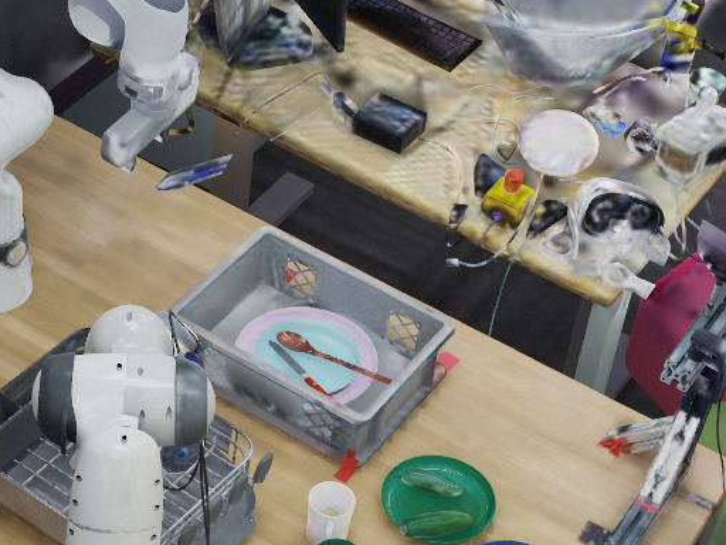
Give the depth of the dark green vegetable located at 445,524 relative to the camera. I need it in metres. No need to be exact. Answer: 3.1
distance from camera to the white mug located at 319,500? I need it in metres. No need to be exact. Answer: 3.1
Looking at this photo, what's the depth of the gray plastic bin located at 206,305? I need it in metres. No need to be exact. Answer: 3.3
